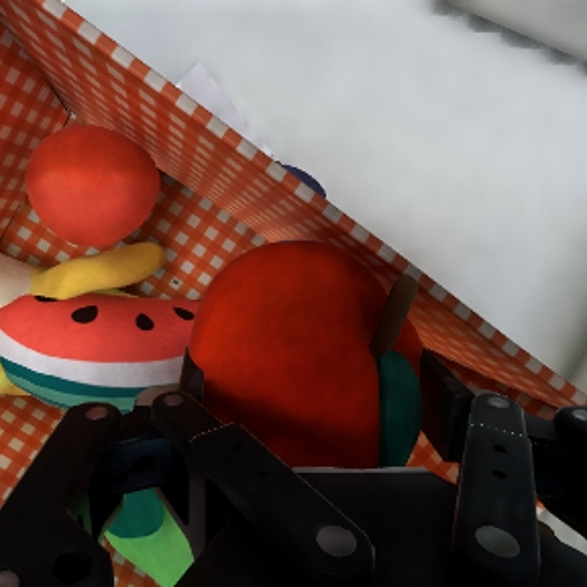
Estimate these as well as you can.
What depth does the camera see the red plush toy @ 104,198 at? about 174 millimetres
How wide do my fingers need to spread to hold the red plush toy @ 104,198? about 50 millimetres
